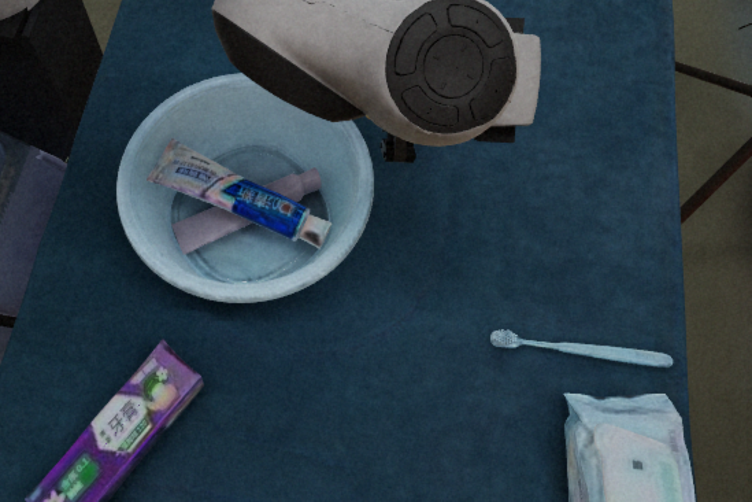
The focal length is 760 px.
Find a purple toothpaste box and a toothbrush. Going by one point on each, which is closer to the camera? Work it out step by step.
Purple toothpaste box: pixel (133, 434), depth ≈ 70.5 cm
Toothbrush: pixel (511, 339), depth ≈ 77.6 cm
Depths: 70.5 < 77.6
Closer: purple toothpaste box
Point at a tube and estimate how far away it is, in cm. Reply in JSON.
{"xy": [210, 229], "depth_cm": 81.6}
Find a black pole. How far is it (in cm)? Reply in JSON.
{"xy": [740, 159], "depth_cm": 157.5}
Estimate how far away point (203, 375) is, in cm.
76.9
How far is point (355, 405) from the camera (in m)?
0.758
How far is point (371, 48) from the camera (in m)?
0.389
